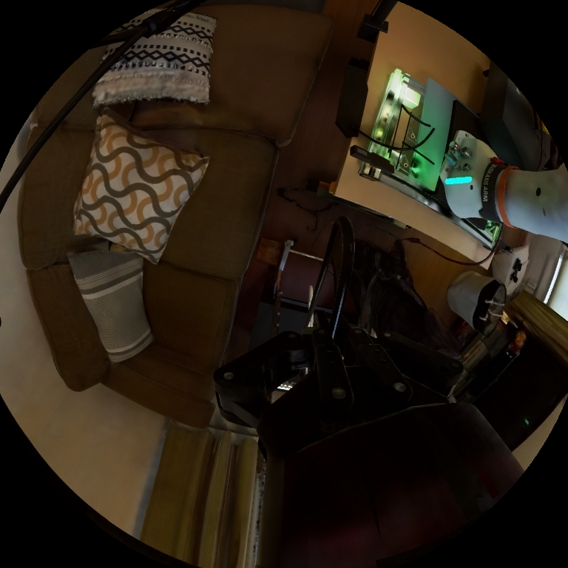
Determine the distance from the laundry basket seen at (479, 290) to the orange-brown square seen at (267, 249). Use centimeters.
I get 147.6 centimeters.
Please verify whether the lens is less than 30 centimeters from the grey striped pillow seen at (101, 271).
no
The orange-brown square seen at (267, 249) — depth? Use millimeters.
Its depth is about 1182 millimeters.
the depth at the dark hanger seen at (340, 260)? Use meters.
0.127 meters or so.
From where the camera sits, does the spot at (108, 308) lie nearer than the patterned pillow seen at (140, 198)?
no
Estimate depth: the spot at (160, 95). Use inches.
Roughly 14.7 inches.
